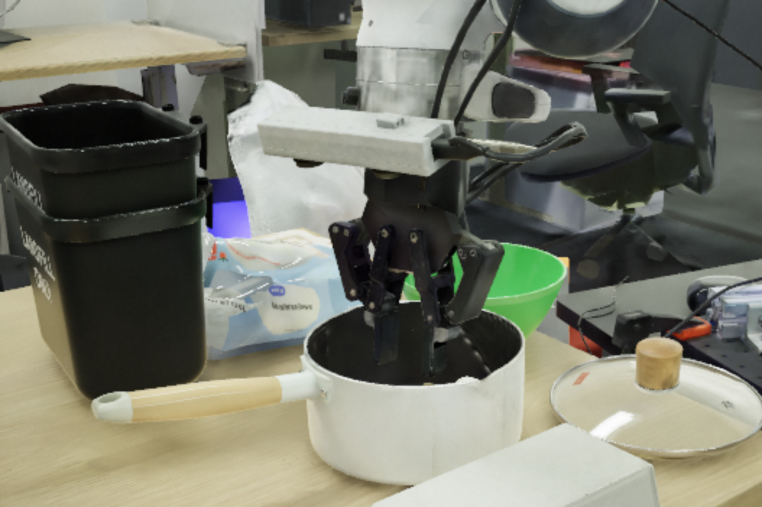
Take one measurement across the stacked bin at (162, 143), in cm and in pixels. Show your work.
True size ≈ 15.5 cm
Edges: (11, 168), (206, 148)
Apparent size = √((206 - 11)² + (168 - 148)²) = 196 px
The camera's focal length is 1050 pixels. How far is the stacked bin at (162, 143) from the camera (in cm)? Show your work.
Depth = focal length · true size / apparent size = 1050 · 15.5 / 196 = 83.0 cm
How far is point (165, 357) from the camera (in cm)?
84.5
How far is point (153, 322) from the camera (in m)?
0.830
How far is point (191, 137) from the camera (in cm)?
80.4
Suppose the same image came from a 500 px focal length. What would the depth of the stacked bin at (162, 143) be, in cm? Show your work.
Depth = focal length · true size / apparent size = 500 · 15.5 / 196 = 39.5 cm
